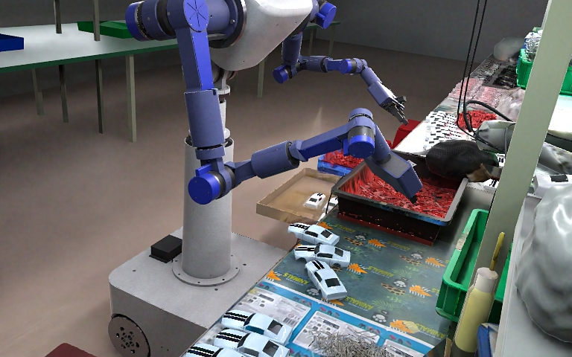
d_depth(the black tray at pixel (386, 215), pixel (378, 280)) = 6.9 inches
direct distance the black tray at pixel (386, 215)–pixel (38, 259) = 69.9 inches
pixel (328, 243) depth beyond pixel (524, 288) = 29.6 inches
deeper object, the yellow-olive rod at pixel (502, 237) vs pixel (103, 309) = pixel (103, 309)
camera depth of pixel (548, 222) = 17.1 inches
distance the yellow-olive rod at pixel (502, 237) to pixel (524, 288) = 10.8 inches
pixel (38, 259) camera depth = 90.3 inches
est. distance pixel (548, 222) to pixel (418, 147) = 62.9 inches
